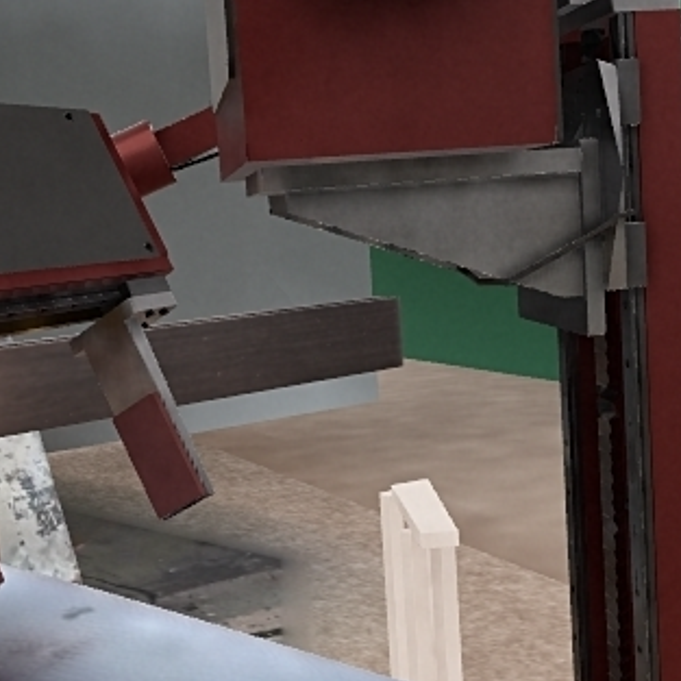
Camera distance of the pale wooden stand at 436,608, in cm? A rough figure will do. 196 cm
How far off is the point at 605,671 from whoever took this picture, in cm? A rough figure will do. 86 cm
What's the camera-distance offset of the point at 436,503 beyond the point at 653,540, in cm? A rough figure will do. 127 cm
